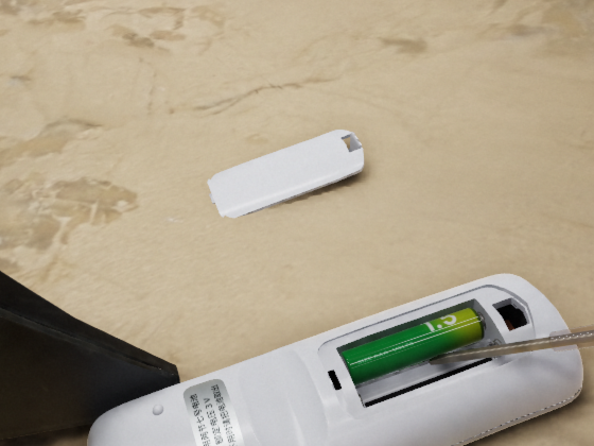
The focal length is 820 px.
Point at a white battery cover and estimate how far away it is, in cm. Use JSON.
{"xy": [274, 186], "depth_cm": 31.6}
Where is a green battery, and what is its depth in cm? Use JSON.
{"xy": [419, 344], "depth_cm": 23.9}
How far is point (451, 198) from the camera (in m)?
0.311
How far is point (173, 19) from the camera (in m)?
0.419
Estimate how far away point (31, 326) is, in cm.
20.5
